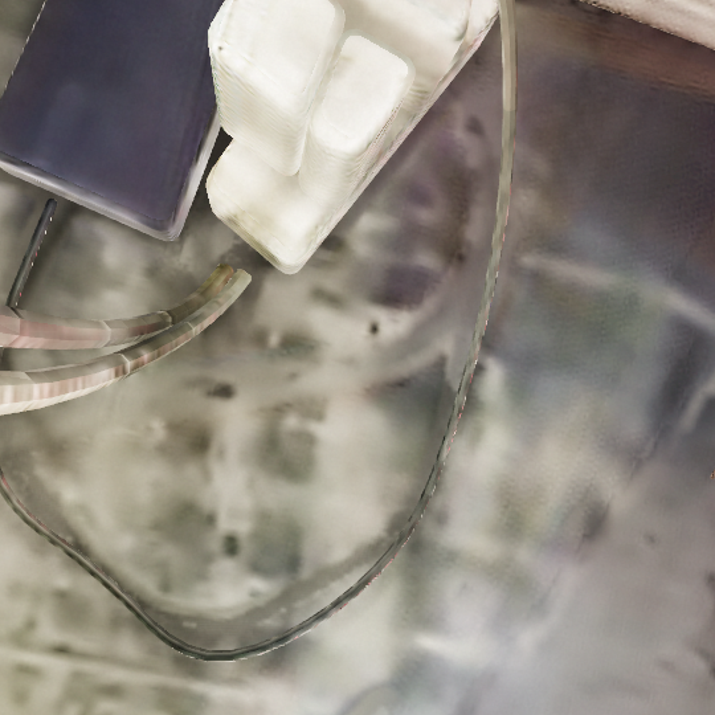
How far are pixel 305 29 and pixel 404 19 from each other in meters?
0.028

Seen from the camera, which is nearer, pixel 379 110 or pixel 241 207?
pixel 379 110

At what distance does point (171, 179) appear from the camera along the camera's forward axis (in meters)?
0.210

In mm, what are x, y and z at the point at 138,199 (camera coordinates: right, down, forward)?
(-69, -50, 208)

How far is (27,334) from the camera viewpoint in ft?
0.305

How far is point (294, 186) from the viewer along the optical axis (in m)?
0.208

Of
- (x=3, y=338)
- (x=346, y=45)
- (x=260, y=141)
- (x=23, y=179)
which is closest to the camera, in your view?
(x=3, y=338)

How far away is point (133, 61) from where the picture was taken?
0.691 ft

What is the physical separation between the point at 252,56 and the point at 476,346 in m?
0.112

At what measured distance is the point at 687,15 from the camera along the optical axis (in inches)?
9.60

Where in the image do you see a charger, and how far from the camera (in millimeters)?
[262,84], 158 millimeters

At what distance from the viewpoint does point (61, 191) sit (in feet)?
0.693

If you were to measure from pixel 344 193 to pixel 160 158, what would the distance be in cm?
6.3

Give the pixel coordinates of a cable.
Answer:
(509, 114)

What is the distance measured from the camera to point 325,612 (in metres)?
0.208

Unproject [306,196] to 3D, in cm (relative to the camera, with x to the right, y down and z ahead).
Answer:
(-1.6, -5.1, 20.8)

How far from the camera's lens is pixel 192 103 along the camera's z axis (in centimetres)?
21.3

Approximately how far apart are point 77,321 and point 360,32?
3.90 inches

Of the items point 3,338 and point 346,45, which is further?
point 346,45
